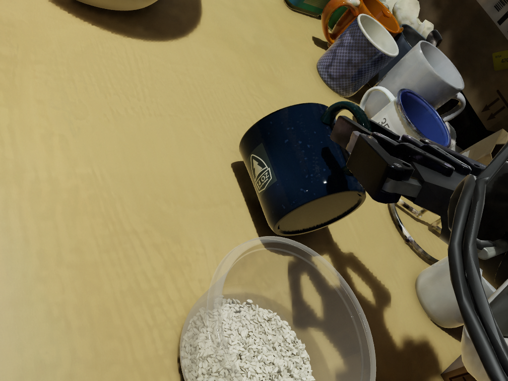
Query: Not the length, the width: how wide is the blue patterned mug seen at 361,51?
Result: 77 millimetres
Query: Along its longest axis, how long is the blue patterned mug seen at 361,51?
Result: 121 millimetres
Query: Which has the larger distance to the camera, the blue patterned mug seen at 361,51 or the dark mug seen at 276,151?
Result: the blue patterned mug
Query: how far apart the dark mug seen at 276,151 and the blue patterned mug seen at 361,51
Result: 310 millimetres
